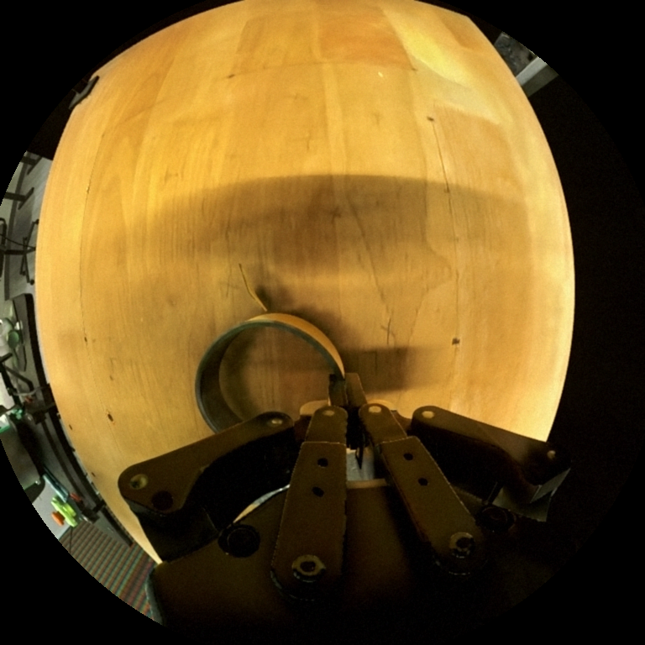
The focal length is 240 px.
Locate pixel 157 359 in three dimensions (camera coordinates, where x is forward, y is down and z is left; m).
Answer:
(0.139, 0.026, 0.118)

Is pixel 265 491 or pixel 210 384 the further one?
pixel 210 384

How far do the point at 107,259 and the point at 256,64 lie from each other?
20.2cm

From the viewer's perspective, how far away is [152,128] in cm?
11.2

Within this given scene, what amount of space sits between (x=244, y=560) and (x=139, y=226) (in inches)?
7.56

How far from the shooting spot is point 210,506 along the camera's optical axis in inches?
1.72

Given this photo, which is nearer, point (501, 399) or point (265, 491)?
point (265, 491)

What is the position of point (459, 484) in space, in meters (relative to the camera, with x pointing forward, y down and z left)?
(0.056, 0.054, -0.046)

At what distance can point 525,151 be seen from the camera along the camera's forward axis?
0.362 feet

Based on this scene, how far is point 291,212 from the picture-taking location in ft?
0.410

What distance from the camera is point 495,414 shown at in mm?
142

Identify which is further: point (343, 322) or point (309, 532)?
point (343, 322)

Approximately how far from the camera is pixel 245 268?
0.130m

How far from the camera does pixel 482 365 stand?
0.448 ft

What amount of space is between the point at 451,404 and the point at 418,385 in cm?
3.3

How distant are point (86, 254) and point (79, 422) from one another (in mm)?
197

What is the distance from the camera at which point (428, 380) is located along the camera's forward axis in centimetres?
13.8
